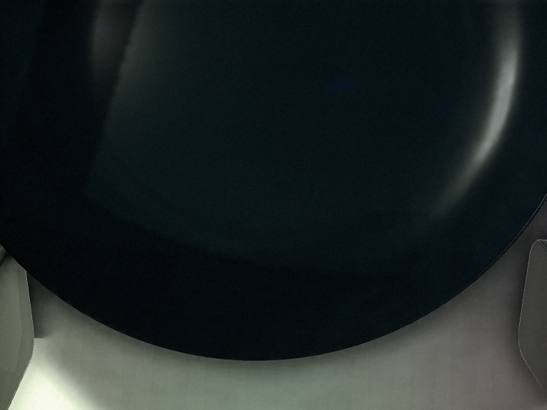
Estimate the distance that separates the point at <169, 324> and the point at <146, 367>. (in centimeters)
1.6 cm
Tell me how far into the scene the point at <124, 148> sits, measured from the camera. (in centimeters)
13.1 cm
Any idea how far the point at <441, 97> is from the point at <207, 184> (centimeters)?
4.0 cm
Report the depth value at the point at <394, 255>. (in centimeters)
13.8 cm
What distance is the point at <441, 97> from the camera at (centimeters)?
13.0 cm
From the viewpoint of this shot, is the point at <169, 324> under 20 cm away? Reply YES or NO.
YES
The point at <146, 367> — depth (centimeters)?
14.9 cm
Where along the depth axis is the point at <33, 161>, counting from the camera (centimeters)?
12.9 cm
